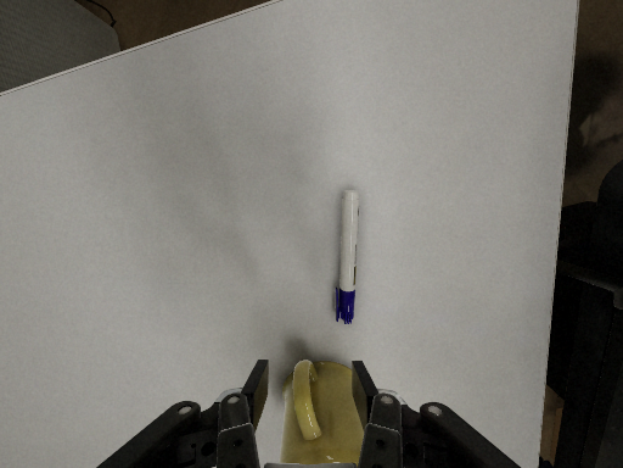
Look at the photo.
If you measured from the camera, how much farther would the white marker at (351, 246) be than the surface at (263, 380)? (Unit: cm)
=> 6.5
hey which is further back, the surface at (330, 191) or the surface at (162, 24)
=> surface at (162, 24)
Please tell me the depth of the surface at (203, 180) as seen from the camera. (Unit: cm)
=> 18.3
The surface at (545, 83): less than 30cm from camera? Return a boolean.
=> True
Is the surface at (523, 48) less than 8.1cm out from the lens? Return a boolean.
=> False
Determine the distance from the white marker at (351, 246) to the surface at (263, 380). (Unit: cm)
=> 11.7
